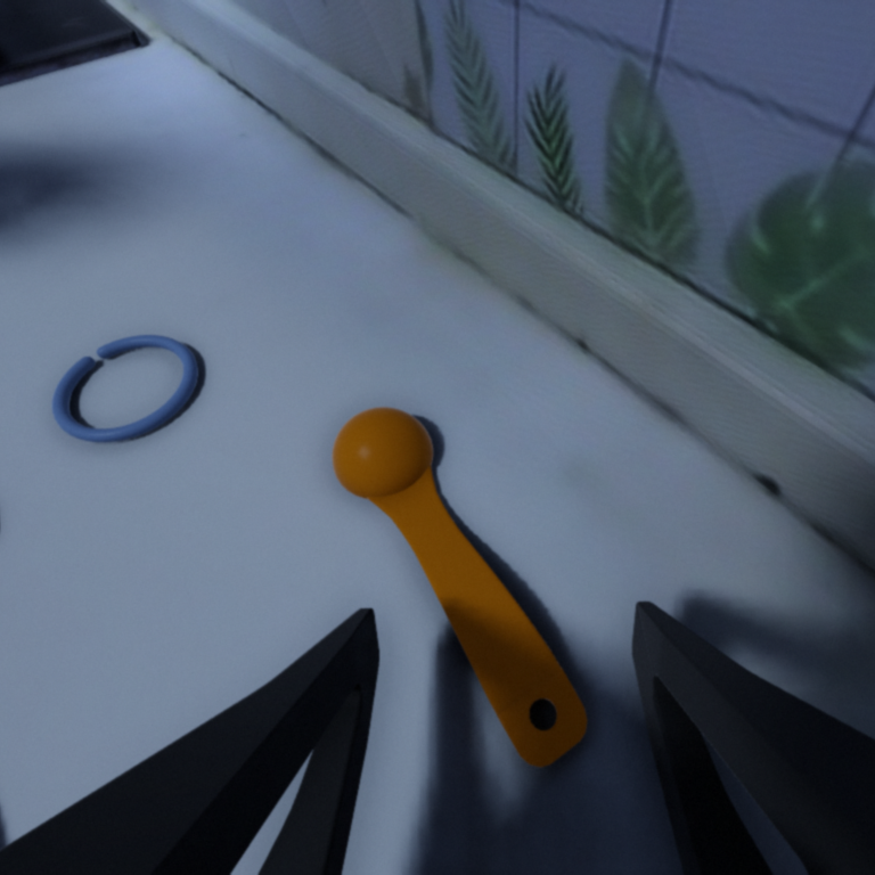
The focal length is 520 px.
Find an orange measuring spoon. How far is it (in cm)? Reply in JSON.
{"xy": [398, 474], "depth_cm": 15.1}
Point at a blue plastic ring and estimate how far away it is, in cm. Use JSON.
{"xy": [188, 364], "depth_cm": 18.0}
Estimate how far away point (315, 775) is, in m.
0.090
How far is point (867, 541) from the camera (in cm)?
14.1
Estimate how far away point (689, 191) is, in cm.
14.1
